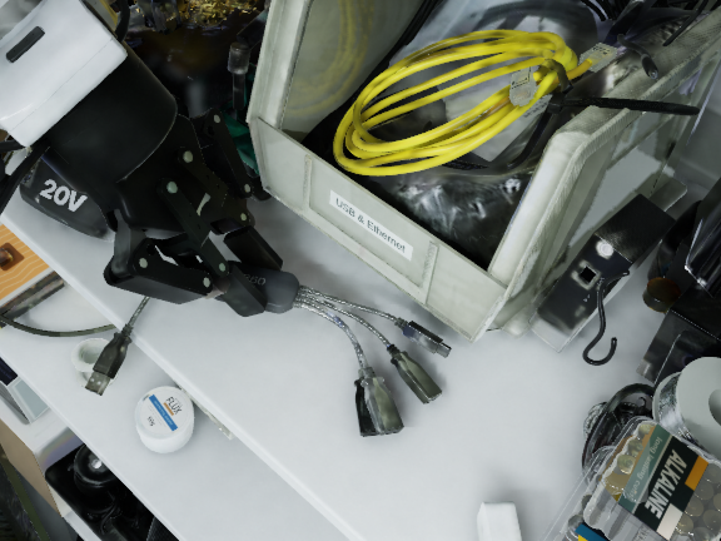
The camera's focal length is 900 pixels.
The distance between the lens and the small battery pack at 651,474 is 41.6 centimeters.
The distance between the lens and the small rectangular box at 583,298 is 54.5 centimeters.
Of the two, the round white container at 165,435 and the yellow cable at 497,117, the one nearest the camera is the yellow cable.
Compared with the spot at pixel 6,56, the spot at pixel 177,319 is farther from the lens by 17.8 centimeters.
